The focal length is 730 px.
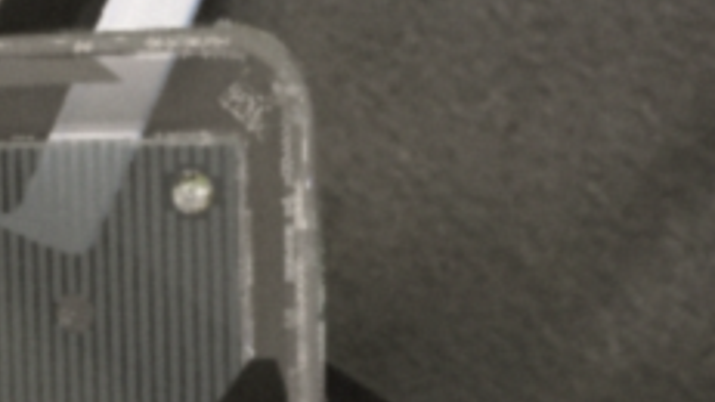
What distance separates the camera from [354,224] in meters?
0.189

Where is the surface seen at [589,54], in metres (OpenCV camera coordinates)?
(0.053, -0.035, 0.189)

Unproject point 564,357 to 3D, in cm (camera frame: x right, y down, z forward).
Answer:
(4.7, 3.7, 19.6)

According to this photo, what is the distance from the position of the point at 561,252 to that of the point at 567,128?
0.030 meters

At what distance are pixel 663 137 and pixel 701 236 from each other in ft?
0.078

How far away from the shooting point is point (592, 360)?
0.641ft

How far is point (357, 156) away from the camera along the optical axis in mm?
187

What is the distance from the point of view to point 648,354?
0.196 meters

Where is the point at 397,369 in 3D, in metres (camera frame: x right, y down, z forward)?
(0.008, 0.041, 0.192)

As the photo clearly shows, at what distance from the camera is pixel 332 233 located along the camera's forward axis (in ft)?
0.619

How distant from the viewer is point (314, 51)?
18.4 cm

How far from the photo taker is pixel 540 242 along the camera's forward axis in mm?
192

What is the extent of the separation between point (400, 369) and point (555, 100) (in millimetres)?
75

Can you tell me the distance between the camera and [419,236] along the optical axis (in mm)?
190

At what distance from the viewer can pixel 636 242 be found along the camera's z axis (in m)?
0.190
